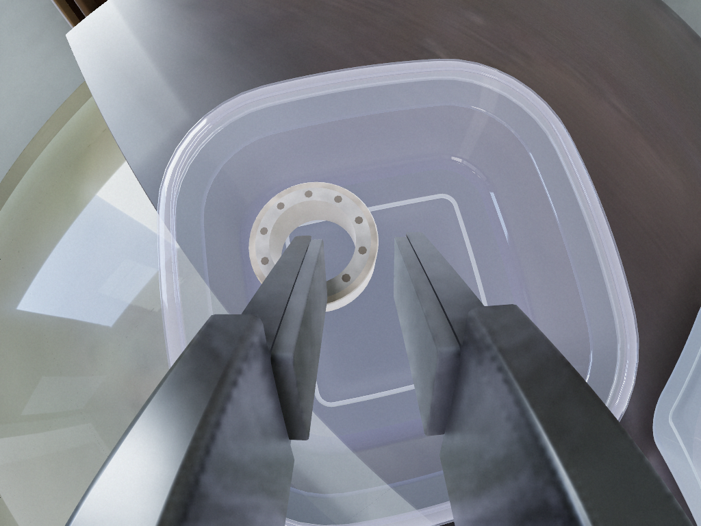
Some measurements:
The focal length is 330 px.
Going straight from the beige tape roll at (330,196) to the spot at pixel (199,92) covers 0.106 metres.
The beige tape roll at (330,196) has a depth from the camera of 0.105 metres.
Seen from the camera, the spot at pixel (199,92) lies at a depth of 0.145 metres.
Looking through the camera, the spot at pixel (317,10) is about 0.159 metres away.
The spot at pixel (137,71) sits 0.153 metres from the camera.
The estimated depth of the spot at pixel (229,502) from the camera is 0.022 metres.
